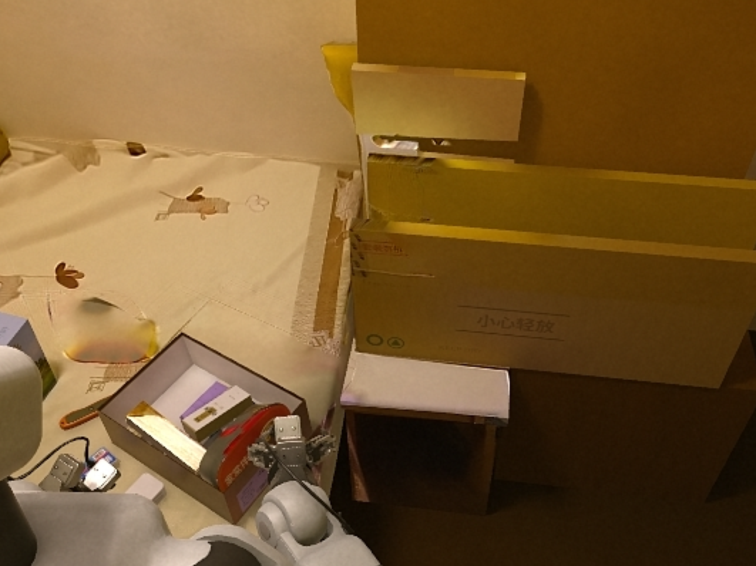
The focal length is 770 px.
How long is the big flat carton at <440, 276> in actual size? 0.83 m
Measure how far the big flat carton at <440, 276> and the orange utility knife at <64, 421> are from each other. 0.85 m
